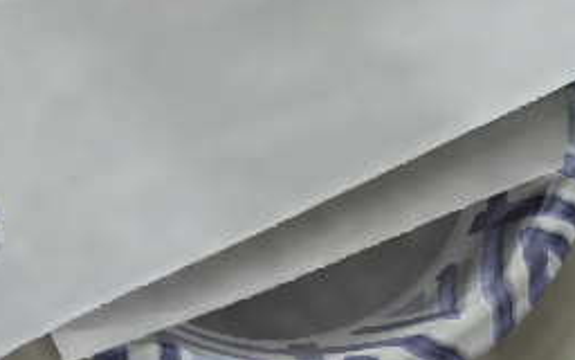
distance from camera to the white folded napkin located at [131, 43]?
48.2 centimetres.
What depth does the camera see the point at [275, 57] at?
48.2 centimetres.
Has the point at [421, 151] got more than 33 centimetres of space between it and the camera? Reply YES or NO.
YES.
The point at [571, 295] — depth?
50.2 centimetres.
